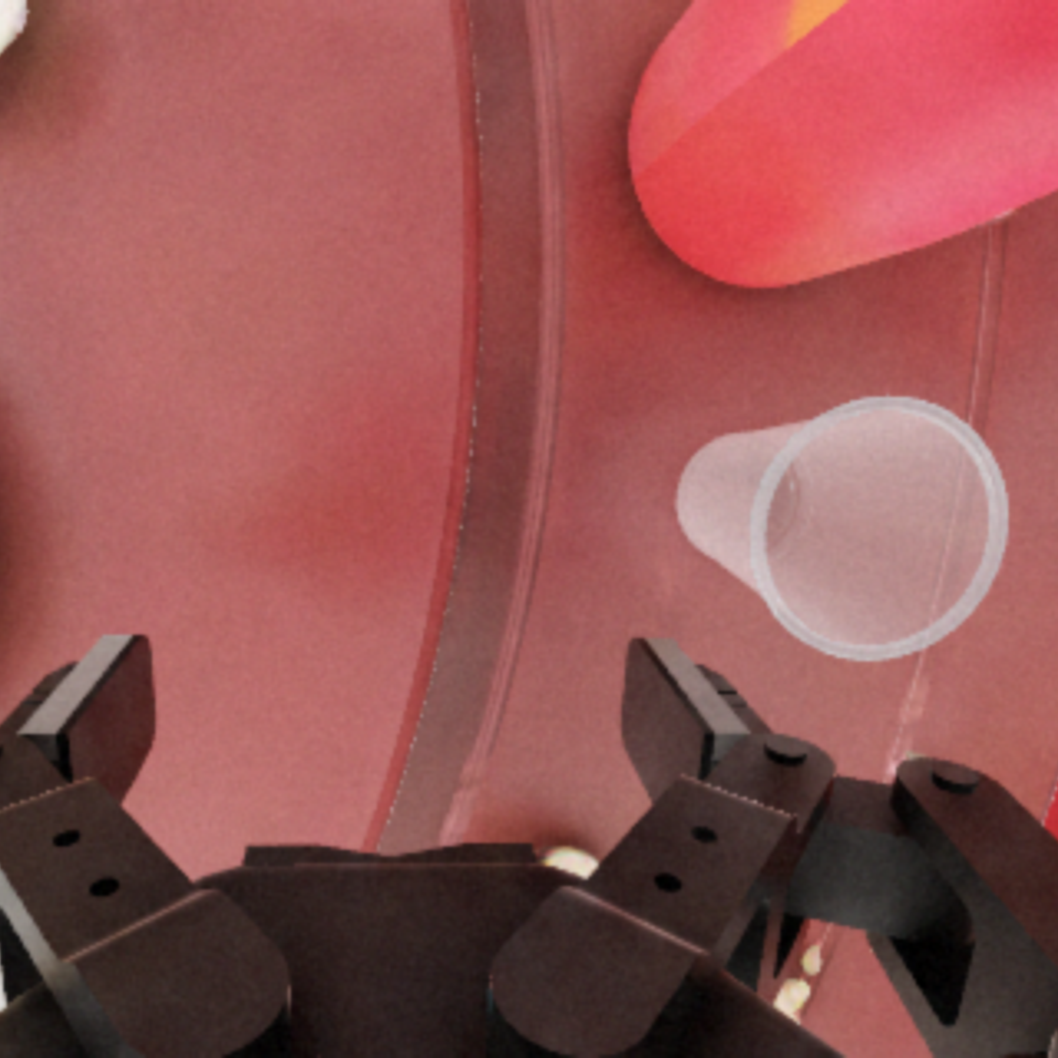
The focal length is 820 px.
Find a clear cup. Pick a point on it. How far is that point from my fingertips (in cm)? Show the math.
Where the fingertips would meet: pixel (391, 671), depth ≈ 15.5 cm
Clear cup: pixel (894, 524), depth ≈ 24.7 cm
Forward = object depth - fingertip depth = 24.7 - 15.5 = 9.2 cm
Right of the fingertips ≈ 14.6 cm
Down from the fingertips ≈ -2.8 cm
Distance = √(forward² + right² + down²) = √(9.2² + 14.6² + (-2.8)²) = 17.5 cm
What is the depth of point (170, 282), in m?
0.23
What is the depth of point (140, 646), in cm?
14.0
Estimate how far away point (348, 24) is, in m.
0.23
